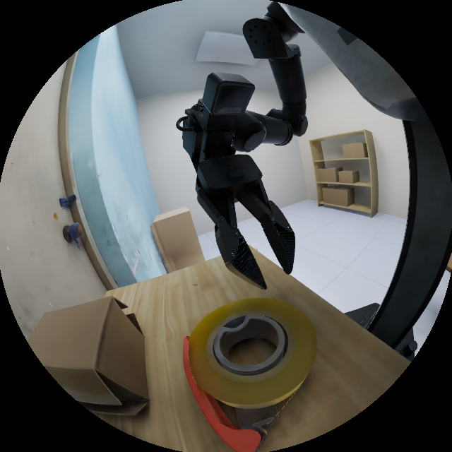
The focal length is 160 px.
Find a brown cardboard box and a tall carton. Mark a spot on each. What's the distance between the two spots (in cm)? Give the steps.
Brown cardboard box: at (104, 342), depth ≈ 9.6 cm
Tall carton: at (178, 254), depth ≈ 153.0 cm
Gap in the image plane ≈ 39.5 cm
Depth gap = 153.0 - 9.6 = 143.4 cm
Total distance = √(gap in the image plane² + depth gap²) = √(39.5² + 143.4²) = 148.7 cm
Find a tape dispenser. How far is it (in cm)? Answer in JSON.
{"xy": [221, 333], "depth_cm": 14.1}
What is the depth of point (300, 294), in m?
0.225
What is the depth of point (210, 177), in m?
0.179
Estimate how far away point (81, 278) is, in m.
0.377
